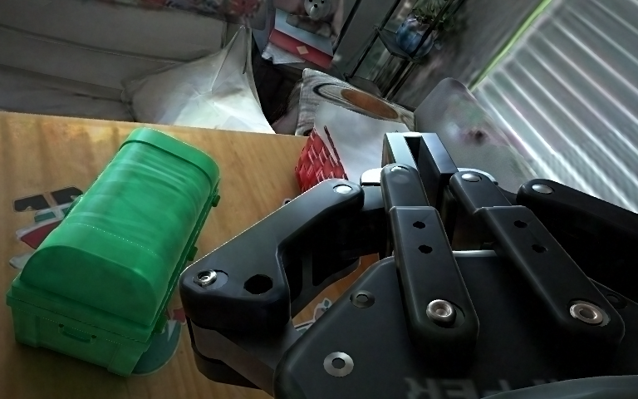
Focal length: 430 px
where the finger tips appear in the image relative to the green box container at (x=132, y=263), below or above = above
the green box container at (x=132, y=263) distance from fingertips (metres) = 0.15
